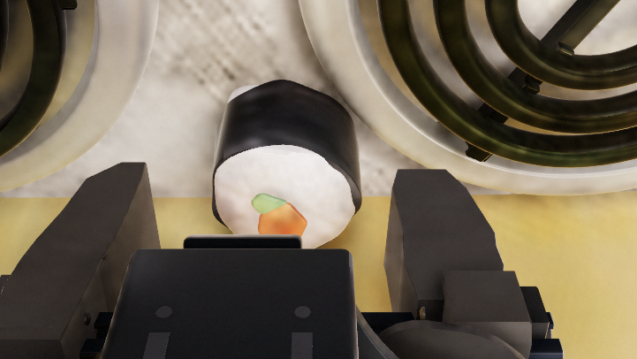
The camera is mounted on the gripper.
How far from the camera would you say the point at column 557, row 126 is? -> About 179 mm.
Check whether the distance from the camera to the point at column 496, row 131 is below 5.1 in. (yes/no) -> No.
